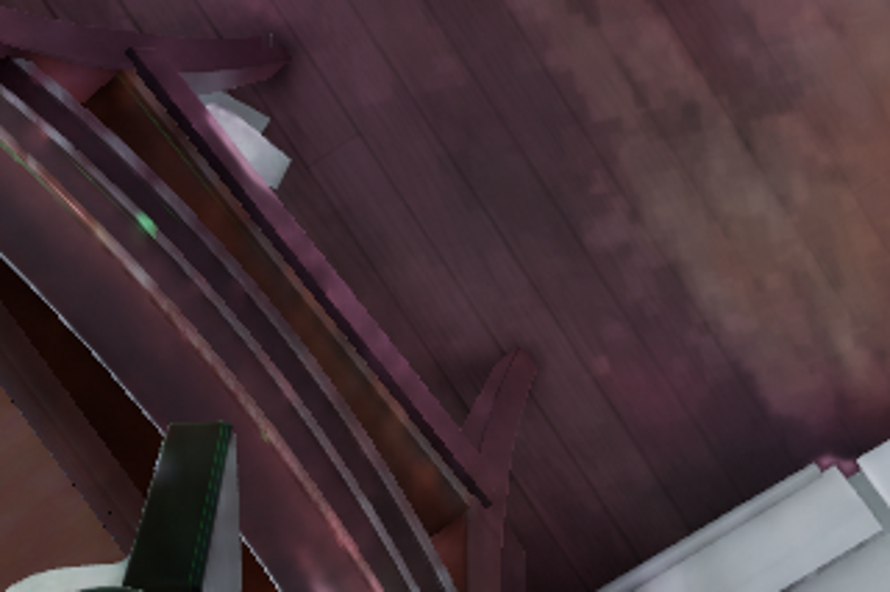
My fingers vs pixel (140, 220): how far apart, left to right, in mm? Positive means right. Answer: -119
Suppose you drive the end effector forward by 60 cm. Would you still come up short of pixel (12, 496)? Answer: nope
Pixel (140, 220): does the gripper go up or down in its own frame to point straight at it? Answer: down
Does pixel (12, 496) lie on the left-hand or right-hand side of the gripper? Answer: left
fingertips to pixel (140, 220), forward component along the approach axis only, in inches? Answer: 16.1
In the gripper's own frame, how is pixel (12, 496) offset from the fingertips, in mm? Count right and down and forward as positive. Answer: -168, 186, 343
